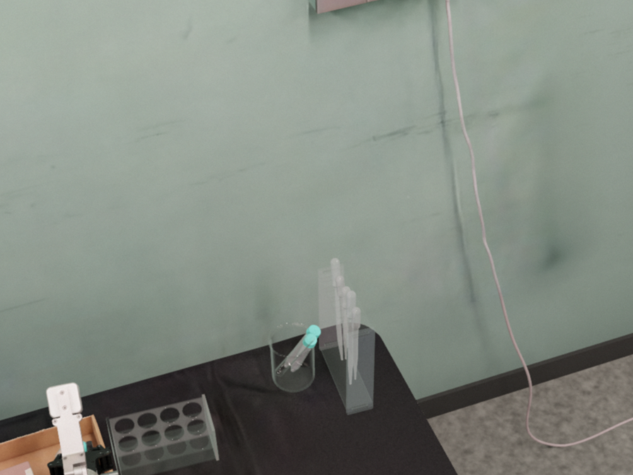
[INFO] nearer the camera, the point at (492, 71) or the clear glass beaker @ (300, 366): clear glass beaker @ (300, 366)
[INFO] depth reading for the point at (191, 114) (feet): 6
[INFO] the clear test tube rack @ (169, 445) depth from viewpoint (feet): 6
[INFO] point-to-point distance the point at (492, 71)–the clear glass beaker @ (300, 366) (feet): 2
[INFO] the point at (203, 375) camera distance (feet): 6
